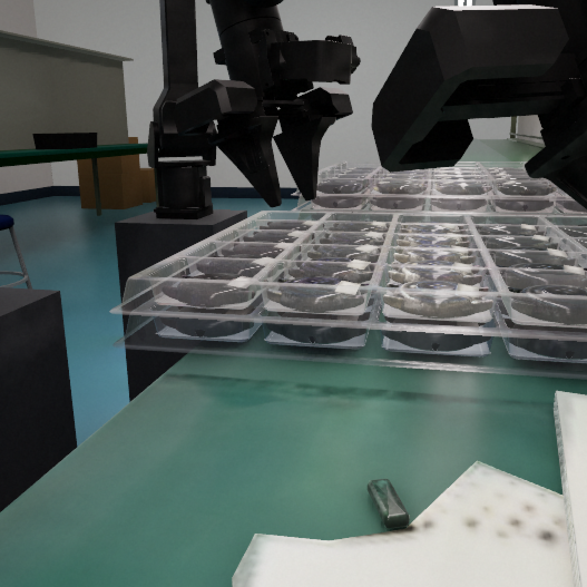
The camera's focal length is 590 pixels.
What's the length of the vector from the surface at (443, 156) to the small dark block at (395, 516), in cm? Estimated: 12.3 cm.
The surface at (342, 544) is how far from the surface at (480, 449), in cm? ~7.6 cm
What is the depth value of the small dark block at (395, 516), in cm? The depth is 17.8 cm.
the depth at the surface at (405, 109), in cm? Approximately 18.3 cm.
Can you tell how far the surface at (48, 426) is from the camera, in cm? The surface at (48, 426) sits about 45.2 cm away.
